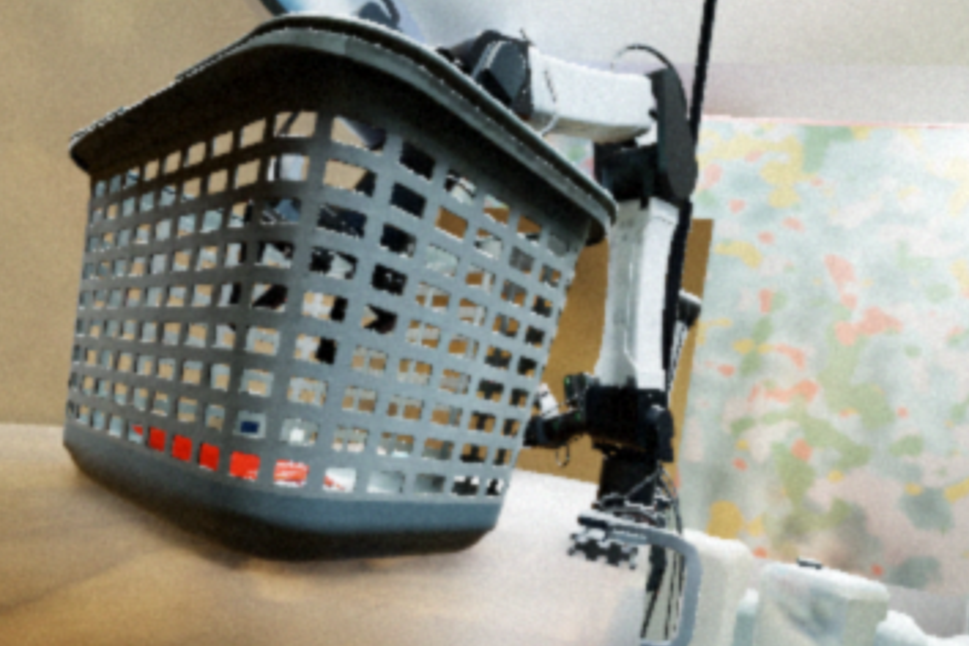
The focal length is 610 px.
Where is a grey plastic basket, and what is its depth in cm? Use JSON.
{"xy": [384, 83], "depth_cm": 31.9}
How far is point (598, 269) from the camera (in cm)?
177.3
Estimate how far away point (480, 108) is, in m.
0.347
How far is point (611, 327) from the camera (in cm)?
65.5
